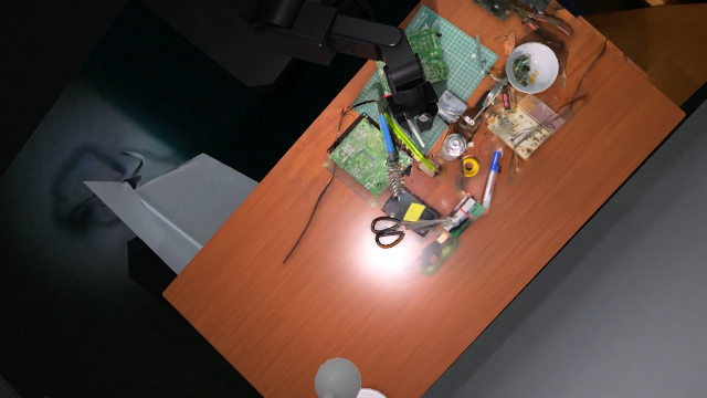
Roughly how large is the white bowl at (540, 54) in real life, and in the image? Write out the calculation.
Actual size ≈ 11.4 cm
Opposite edges: (505, 67), (558, 67)
Apparent size = 558 − 505 = 53 px
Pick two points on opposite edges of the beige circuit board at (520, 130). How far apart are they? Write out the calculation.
Actual size ≈ 11.6 cm
Opposite edges: (499, 113), (537, 145)
Apparent size = √((537 − 499)² + (145 − 113)²) = 50 px
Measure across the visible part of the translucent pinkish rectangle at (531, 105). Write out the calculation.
Actual size ≈ 7.3 cm
Opposite edges: (523, 98), (547, 118)
Apparent size = √((547 − 523)² + (118 − 98)²) = 31 px
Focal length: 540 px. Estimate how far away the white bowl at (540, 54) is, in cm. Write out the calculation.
Distance = focal length × actual size / apparent size = 540 × 11.4 / 53 = 116.2 cm
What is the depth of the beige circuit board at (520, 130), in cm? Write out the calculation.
Distance = focal length × actual size / apparent size = 540 × 11.6 / 50 = 125.3 cm
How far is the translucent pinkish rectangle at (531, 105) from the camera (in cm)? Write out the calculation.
Distance = focal length × actual size / apparent size = 540 × 7.3 / 31 = 127.2 cm
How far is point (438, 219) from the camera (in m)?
1.248
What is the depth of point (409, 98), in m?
1.124
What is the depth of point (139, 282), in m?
2.106
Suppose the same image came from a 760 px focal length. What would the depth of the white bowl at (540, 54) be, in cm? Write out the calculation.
Distance = focal length × actual size / apparent size = 760 × 11.4 / 53 = 163.5 cm
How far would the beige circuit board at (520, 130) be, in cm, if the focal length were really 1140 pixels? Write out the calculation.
Distance = focal length × actual size / apparent size = 1140 × 11.6 / 50 = 264.5 cm
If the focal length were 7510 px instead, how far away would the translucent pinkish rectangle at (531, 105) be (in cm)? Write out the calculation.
Distance = focal length × actual size / apparent size = 7510 × 7.3 / 31 = 1768.5 cm
